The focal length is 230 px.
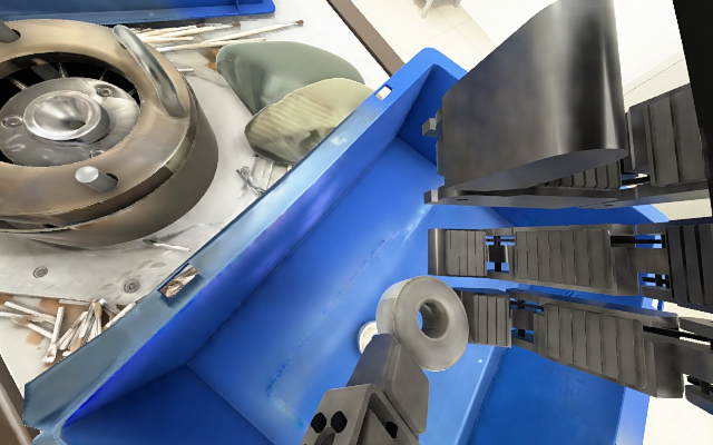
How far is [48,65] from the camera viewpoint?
221 millimetres

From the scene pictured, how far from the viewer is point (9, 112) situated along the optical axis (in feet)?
0.64

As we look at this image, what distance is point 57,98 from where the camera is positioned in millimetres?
197

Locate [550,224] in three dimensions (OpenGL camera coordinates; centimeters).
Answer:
(24.3, -0.2, -28.9)

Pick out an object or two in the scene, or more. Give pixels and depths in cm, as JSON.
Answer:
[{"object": "grey ring", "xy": [450, 318], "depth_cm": 9.8}, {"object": "brush", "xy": [217, 39], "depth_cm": 33.3}]

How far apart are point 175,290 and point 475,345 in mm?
326

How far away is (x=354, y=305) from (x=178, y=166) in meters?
0.22

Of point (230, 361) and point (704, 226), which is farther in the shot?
point (230, 361)

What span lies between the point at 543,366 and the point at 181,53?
22.35 inches

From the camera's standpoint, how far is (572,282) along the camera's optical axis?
0.281 feet

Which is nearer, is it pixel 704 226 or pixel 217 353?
pixel 704 226

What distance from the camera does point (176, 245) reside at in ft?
0.80

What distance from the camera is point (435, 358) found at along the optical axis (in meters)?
0.09

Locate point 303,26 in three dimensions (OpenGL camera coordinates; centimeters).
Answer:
(-8.7, 32.3, -38.0)

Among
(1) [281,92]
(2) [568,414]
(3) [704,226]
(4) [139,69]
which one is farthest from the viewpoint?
(1) [281,92]

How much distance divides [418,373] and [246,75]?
0.35 m

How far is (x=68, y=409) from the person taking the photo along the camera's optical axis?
108 mm

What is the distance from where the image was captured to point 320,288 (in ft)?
0.82
